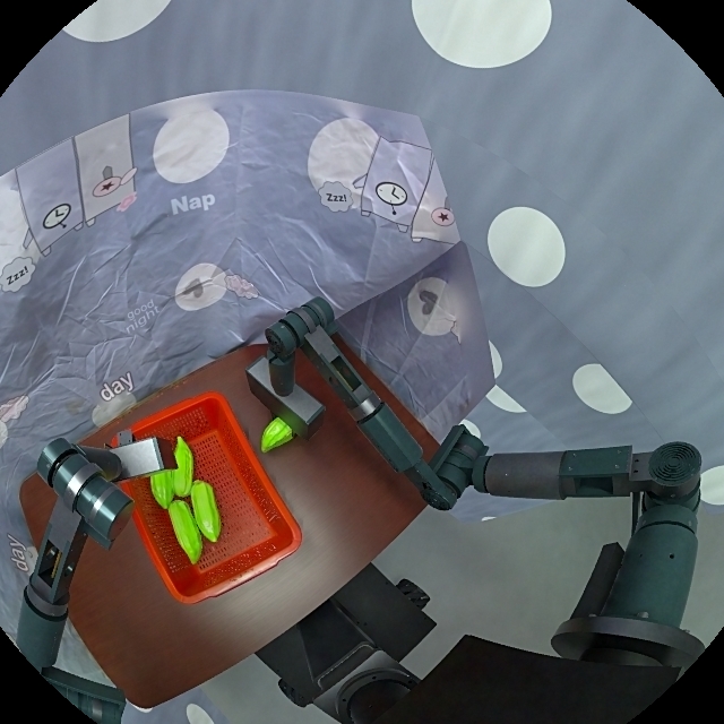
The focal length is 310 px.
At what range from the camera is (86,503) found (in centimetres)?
15.9

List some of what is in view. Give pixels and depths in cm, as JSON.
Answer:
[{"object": "red plastic basket", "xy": [286, 537], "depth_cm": 47.6}, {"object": "green bitter melon", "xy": [282, 431], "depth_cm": 60.1}]

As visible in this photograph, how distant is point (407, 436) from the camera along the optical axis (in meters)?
0.425

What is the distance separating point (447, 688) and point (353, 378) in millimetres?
406

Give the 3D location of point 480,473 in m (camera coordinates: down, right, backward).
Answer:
(0.163, 0.173, -0.410)

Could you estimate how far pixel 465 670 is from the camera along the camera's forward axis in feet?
0.616

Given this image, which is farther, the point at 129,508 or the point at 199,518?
the point at 199,518

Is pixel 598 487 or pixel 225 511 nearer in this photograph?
pixel 598 487

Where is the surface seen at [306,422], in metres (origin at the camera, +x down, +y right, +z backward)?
(0.096, -0.088, -0.477)

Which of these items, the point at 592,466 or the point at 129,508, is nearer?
the point at 129,508

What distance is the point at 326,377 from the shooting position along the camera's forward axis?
1.397ft

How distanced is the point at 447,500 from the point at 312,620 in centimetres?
63.9

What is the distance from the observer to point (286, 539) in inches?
18.63

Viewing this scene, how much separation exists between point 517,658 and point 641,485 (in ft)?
0.743

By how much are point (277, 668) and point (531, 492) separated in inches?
40.46

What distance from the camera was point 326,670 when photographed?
13.76 inches

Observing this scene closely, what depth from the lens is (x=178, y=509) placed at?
1.524 ft

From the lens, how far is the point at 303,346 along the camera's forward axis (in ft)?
1.371
